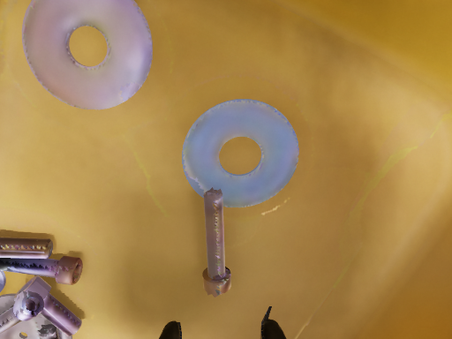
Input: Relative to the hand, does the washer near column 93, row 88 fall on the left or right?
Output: left
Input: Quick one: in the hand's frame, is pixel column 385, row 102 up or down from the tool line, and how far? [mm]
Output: 55mm up
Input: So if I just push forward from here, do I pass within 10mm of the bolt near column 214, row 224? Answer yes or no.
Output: no
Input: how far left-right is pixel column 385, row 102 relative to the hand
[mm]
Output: 45mm to the right
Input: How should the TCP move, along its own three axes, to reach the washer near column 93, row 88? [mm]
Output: 35mm to the left, then 60mm up, then 29mm forward
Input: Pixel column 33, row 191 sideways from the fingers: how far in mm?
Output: 58mm to the left
